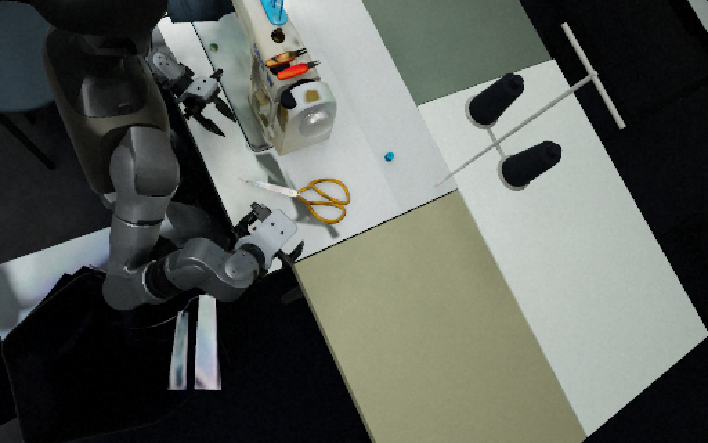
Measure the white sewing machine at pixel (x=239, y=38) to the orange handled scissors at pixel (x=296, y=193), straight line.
Just about 42.2 centimetres.

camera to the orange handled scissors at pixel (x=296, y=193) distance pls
Close to 99.4 centimetres.

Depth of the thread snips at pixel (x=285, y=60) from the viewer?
I'd estimate 80.7 centimetres.

